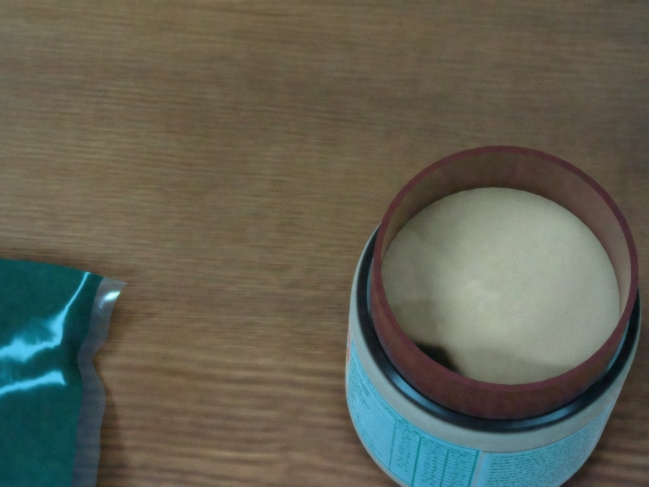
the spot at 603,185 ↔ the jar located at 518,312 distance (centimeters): 9.4
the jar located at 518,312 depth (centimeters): 62.3
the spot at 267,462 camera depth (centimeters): 67.6
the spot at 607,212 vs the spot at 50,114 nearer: spot at 607,212
